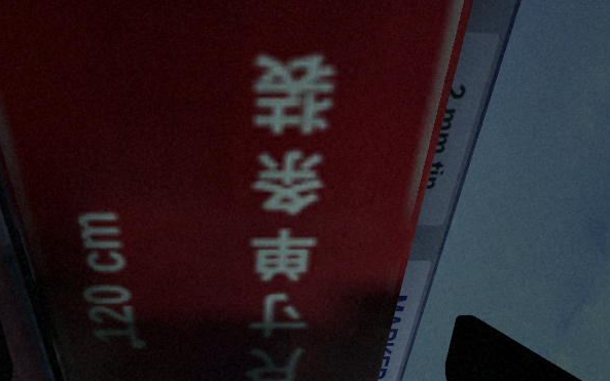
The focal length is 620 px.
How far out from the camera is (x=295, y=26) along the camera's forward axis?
7.5 centimetres

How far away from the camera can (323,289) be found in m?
0.10

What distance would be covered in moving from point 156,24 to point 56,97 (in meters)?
0.02

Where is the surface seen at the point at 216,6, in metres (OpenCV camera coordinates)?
(-0.010, -0.021, 0.072)

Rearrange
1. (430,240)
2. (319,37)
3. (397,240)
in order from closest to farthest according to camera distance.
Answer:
(319,37) < (397,240) < (430,240)

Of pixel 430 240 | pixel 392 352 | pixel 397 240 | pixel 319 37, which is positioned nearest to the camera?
pixel 319 37

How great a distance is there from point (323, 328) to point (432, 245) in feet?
0.15

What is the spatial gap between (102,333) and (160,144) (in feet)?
0.14

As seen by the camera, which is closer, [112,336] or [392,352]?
[112,336]

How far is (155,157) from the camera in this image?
0.08 metres

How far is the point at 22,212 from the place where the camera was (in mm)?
87

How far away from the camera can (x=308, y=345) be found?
0.11m

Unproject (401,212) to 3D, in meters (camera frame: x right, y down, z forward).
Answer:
(0.014, 0.003, 0.094)

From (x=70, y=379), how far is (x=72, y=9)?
0.07 meters

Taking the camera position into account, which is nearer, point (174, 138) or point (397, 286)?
point (174, 138)

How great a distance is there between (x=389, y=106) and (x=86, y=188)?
1.70 inches

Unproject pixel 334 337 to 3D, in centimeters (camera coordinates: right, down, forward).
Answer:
(0.5, 2.6, 11.0)

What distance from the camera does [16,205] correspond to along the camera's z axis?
8.6cm

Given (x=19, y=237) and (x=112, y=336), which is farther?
(x=19, y=237)

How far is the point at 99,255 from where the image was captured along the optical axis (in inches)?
3.67

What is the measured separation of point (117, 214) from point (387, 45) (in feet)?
0.14

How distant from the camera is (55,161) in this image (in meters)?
0.08

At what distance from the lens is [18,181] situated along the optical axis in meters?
0.08
